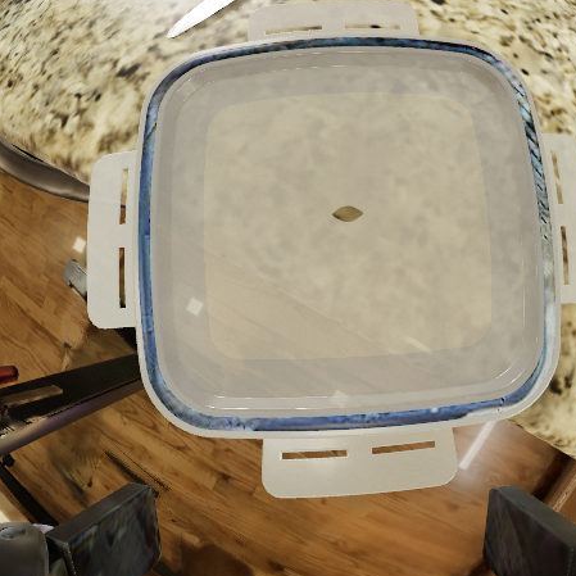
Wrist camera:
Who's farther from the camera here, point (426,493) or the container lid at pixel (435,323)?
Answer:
Point (426,493).
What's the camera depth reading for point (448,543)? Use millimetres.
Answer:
963 millimetres.
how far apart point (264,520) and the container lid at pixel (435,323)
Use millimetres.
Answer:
1189 millimetres.
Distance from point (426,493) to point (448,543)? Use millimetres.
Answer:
249 millimetres.
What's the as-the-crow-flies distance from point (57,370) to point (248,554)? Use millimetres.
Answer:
962 millimetres.
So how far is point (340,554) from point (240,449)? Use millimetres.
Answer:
518 millimetres.
